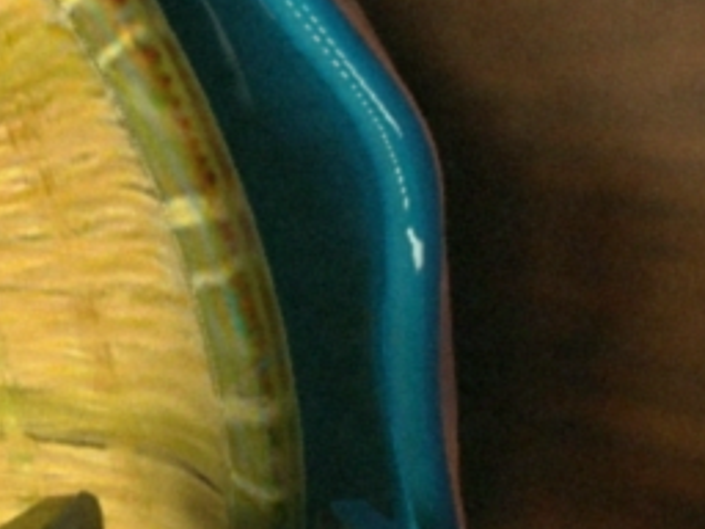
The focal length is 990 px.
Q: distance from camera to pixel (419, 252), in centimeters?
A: ~9.5 centimeters.
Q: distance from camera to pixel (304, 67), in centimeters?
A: ~11.0 centimeters.
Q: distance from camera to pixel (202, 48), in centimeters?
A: ~11.9 centimeters.
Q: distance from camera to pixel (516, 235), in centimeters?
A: ~11.8 centimeters.
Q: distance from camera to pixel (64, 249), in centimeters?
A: ~12.0 centimeters.
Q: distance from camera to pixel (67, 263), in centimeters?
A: ~12.0 centimeters.
